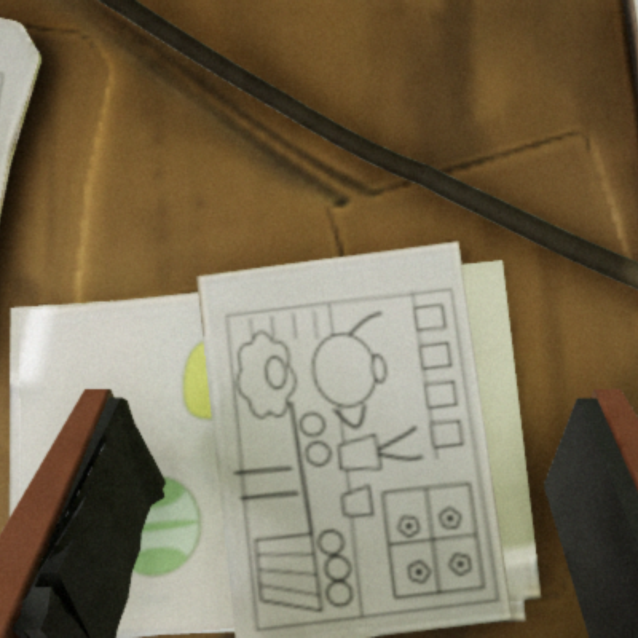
How much do the fingers need to go left or right to get in line with pixel [24, 479]? No need to be exact.
left: 0.07 m
